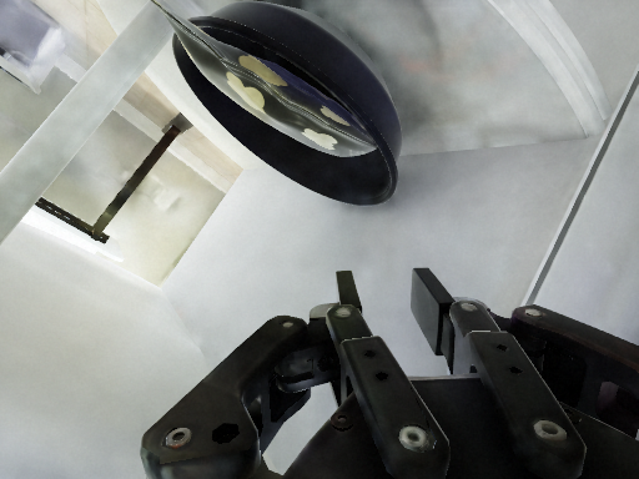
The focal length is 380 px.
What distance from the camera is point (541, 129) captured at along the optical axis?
8.44 inches

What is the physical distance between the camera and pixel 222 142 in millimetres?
594

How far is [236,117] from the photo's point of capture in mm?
336

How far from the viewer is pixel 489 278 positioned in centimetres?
19.7

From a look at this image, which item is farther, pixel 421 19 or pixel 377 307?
pixel 377 307

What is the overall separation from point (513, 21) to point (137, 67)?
28.6 cm

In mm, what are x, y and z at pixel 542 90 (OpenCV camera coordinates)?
(113, -76, 192)

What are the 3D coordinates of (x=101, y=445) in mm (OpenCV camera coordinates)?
(-87, 82, 151)

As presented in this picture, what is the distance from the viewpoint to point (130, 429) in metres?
0.174

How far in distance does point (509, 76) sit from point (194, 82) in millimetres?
221

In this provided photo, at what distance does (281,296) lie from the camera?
0.337m

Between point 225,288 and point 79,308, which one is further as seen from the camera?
point 225,288

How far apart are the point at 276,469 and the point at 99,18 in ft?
5.387

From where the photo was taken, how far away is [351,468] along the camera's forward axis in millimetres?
72

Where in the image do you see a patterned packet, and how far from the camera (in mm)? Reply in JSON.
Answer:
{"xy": [332, 132], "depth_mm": 168}

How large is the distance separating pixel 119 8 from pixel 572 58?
1.323ft

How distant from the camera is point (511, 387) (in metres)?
0.082
